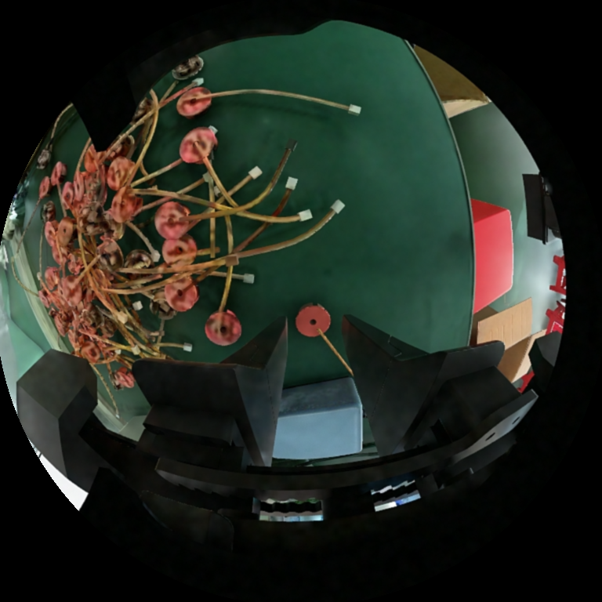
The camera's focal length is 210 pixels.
Measured from the camera, pixel (382, 409) is 7 cm away.
Pixel (277, 283) lies at roughly 12 cm from the camera.
The direct distance between pixel (168, 269) and pixel (199, 449) works out to 8 cm.
Along the camera's viewing axis, pixel (266, 138) is 8 cm out.
Pixel (199, 449) is at a depth of 4 cm.
Along the camera's viewing axis, pixel (168, 269) is 8 cm out.
From the camera's viewpoint, the farther of pixel (250, 335) and pixel (266, 119) is pixel (250, 335).
